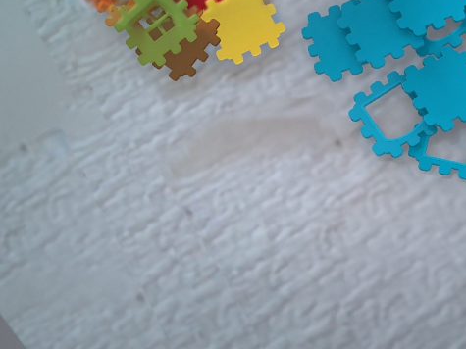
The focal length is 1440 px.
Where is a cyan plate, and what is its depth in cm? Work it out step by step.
Position in the image: (386, 36)
Opposite edges: (348, 44), (401, 15)
Apparent span = √((401 - 348)² + (44 - 15)²) = 60 px
True span ≈ 4.4 cm
Distance = focal length × true span / apparent span = 1440 × 4.4 / 60 = 105.6 cm
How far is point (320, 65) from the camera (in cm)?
103.1
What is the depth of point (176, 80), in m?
1.036
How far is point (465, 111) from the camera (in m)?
1.012
